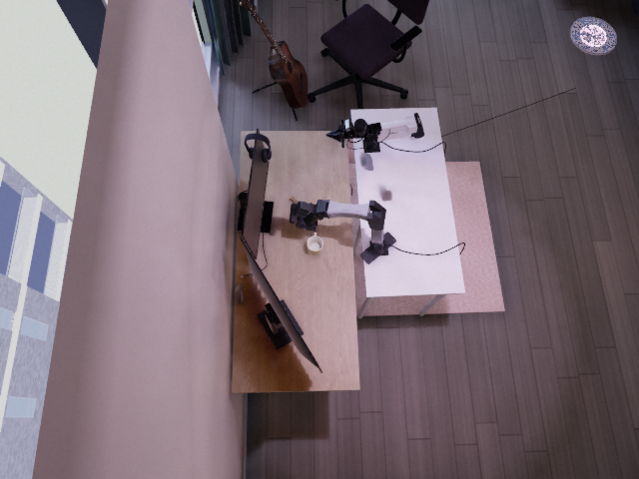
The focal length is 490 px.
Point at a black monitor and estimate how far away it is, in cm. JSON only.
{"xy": [258, 214], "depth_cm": 238.1}
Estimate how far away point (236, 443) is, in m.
2.553
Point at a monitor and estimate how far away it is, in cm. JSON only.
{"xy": [286, 326], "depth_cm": 200.4}
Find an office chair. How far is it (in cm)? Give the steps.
Pixel: (375, 35)
Endpoints: (320, 40), (403, 59)
Apparent size = sqrt((403 - 320)**2 + (59 - 40)**2) = 85 px
Actual size ~ 57.2 cm
Depth = focal length * actual size / apparent size = 490 * 57.2 / 85 = 329.7 cm
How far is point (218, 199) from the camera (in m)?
2.075
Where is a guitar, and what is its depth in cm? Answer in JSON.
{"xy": [282, 72], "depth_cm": 329.7}
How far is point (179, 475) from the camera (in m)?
1.373
